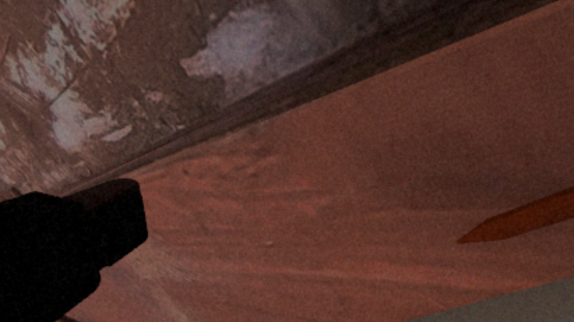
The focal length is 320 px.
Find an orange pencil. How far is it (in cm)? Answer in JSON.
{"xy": [488, 230], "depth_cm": 13.6}
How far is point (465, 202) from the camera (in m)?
0.141
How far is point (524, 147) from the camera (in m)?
0.117
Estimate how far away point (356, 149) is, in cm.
15.3
